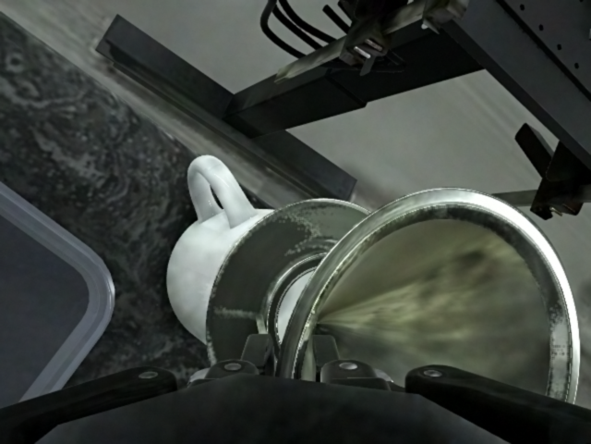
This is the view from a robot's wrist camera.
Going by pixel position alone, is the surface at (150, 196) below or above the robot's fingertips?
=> above
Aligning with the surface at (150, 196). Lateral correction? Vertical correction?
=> 7.7 centimeters left; 5.3 centimeters up
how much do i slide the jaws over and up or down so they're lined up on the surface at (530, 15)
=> 19.4 centimeters right; 20.2 centimeters up
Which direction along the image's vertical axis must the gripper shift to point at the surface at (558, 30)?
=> up
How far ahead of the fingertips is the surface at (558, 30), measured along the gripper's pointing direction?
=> 31.6 centimeters
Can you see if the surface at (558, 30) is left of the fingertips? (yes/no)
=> no
